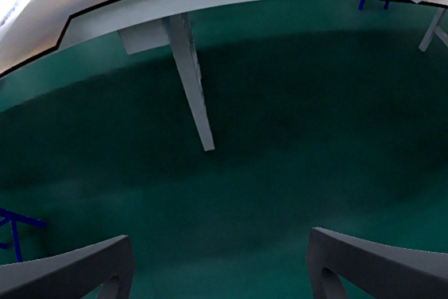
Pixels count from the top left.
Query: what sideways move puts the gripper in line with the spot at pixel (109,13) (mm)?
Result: 74 millimetres to the left
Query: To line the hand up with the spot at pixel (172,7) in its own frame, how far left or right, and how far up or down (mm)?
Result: 32 millimetres to the left, 109 millimetres up
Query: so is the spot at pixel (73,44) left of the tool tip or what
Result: yep
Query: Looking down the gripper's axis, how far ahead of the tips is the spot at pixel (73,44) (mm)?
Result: 94 millimetres
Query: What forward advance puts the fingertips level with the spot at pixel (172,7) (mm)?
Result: 94 millimetres
